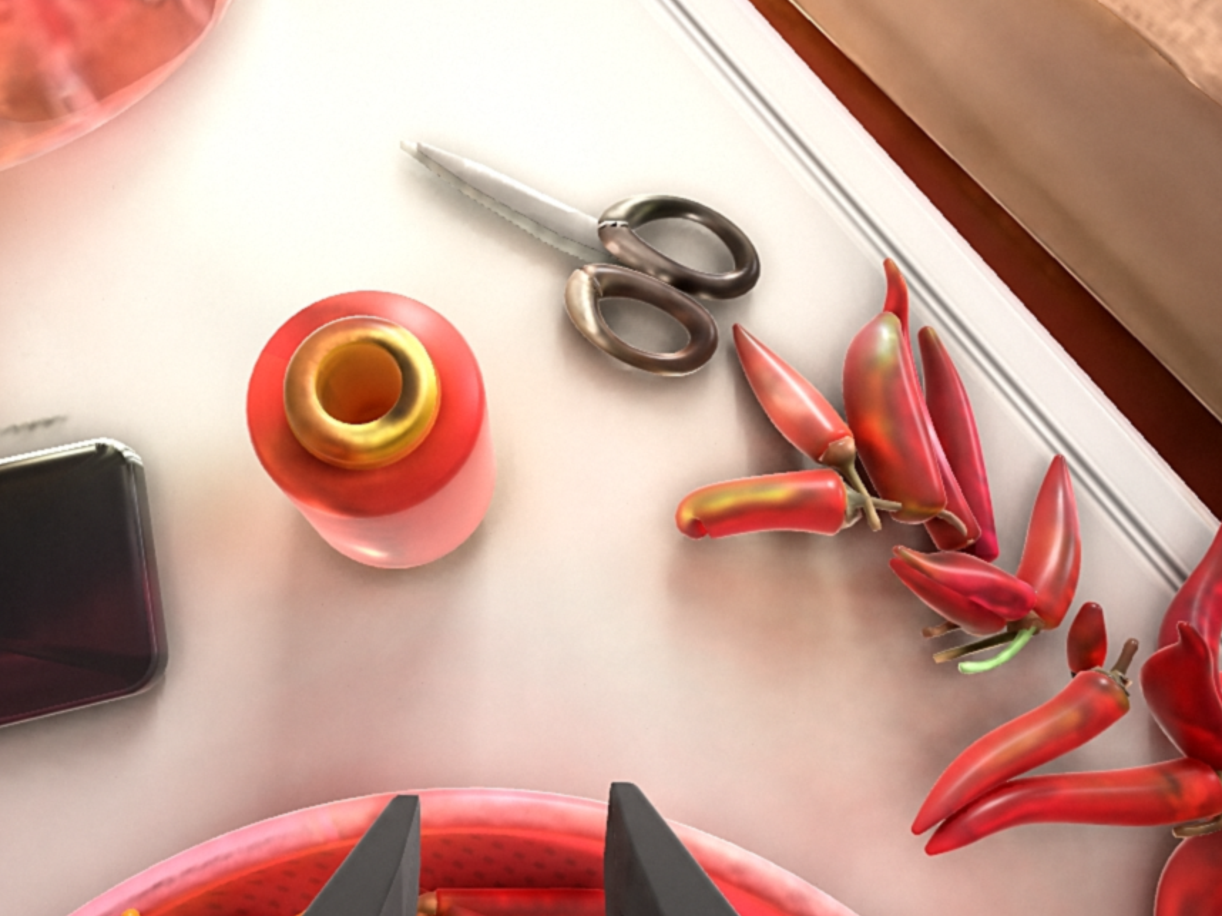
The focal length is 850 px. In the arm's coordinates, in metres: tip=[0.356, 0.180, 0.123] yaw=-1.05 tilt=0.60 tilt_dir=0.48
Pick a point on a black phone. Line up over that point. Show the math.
Black phone: pixel (34, 540)
Where the gripper would land: (494, 722)
Gap right in the image ≈ -0.146 m
Gap up in the image ≈ 0.050 m
Image right, in the arm's axes = (cos(yaw), sin(yaw)) = (cos(-1.05), sin(-1.05)) = (0.498, -0.867)
Image up, in the arm's axes = (-sin(yaw), cos(yaw)) = (0.867, 0.498)
Move = gap right · image right + gap up · image up = -0.146 · (0.498, -0.867) + 0.050 · (0.867, 0.498) = (-0.029, 0.151) m
Goal = tip + move = (0.356, 0.180) + (-0.029, 0.151) = (0.327, 0.331) m
Distance to move = √((-0.029)² + 0.151²) = 0.154 m
Already lined up (within 0.02 m)? 0.154 ≥ 0.02, so no
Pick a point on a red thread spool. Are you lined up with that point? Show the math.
Red thread spool: pixel (410, 446)
Where the gripper would land: (494, 722)
Gap right in the image ≈ -0.023 m
Gap up in the image ≈ 0.066 m
Image right, in the arm's axes = (cos(yaw), sin(yaw)) = (cos(-1.05), sin(-1.05)) = (0.498, -0.867)
Image up, in the arm's axes = (-sin(yaw), cos(yaw)) = (0.867, 0.498)
Move = gap right · image right + gap up · image up = -0.023 · (0.498, -0.867) + 0.066 · (0.867, 0.498) = (0.046, 0.053) m
Goal = tip + move = (0.356, 0.180) + (0.046, 0.053) = (0.402, 0.233) m
Distance to move = √(0.046² + 0.053²) = 0.070 m
Lined up (within 0.02 m)? 0.070 ≥ 0.02, so no
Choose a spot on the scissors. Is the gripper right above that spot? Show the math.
Scissors: pixel (618, 250)
Where the gripper would land: (494, 722)
Gap right in the image ≈ 0.037 m
Gap up in the image ≈ 0.160 m
Image right, in the arm's axes = (cos(yaw), sin(yaw)) = (cos(-1.05), sin(-1.05)) = (0.498, -0.867)
Image up, in the arm's axes = (-sin(yaw), cos(yaw)) = (0.867, 0.498)
Move = gap right · image right + gap up · image up = 0.037 · (0.498, -0.867) + 0.160 · (0.867, 0.498) = (0.157, 0.048) m
Goal = tip + move = (0.356, 0.180) + (0.157, 0.048) = (0.513, 0.228) m
Distance to move = √(0.157² + 0.048²) = 0.164 m
Lined up (within 0.02 m)? 0.164 ≥ 0.02, so no
